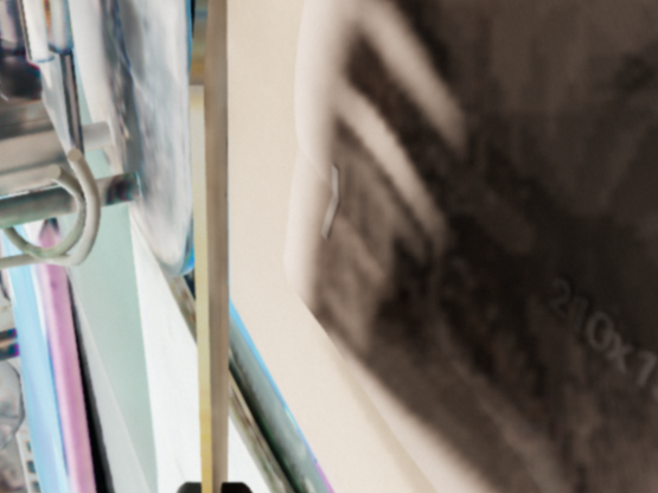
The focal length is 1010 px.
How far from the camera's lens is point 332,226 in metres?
0.315

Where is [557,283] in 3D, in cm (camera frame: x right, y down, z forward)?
(4.4, 0.7, 19.8)

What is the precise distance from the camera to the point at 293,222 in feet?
1.129

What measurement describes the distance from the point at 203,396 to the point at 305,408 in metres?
0.313

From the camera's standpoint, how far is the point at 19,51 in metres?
0.497

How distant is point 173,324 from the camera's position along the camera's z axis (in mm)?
568

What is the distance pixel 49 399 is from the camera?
132.8 cm

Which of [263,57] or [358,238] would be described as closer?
[358,238]

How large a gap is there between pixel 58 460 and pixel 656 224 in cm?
129.6

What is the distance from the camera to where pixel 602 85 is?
0.180m

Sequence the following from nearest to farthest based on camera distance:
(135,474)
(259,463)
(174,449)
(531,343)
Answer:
(531,343) < (259,463) < (174,449) < (135,474)

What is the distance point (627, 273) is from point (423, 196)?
0.072 metres

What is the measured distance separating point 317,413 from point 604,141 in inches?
9.08

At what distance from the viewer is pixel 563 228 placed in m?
0.193

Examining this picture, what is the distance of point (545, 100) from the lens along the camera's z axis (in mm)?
191

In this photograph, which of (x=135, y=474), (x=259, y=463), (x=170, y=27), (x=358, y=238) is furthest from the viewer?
(x=135, y=474)

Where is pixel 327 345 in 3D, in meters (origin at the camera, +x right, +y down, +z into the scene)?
(-0.001, 0.035, 0.362)

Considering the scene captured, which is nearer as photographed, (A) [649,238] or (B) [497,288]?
(A) [649,238]

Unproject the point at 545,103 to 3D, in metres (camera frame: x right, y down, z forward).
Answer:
(0.040, -0.027, 0.191)

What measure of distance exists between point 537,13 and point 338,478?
236 millimetres

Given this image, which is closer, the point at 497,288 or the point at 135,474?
the point at 497,288

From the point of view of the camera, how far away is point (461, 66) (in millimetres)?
217

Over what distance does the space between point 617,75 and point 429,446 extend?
0.454 ft
